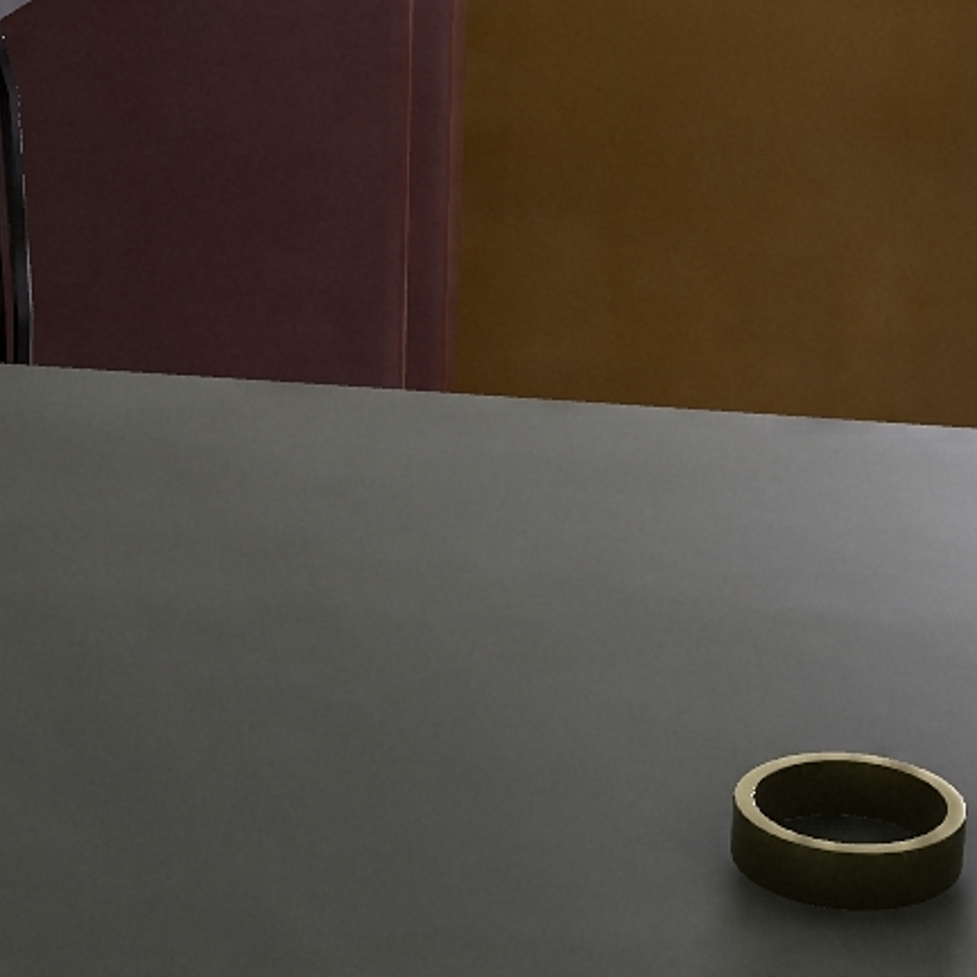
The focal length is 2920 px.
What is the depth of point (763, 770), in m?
0.259
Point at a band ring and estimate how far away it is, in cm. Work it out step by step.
Position in the image: (867, 781)
Edges: (733, 823), (965, 840)
Size in pixels = √((965 - 733)² + (840 - 823)²) = 233 px
Physical size ≈ 2.0 cm
Depth = focal length × physical size / size in pixels = 2920 × 2.0 / 233 = 25.1 cm
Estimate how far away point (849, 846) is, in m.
0.246
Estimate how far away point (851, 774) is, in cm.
26.2
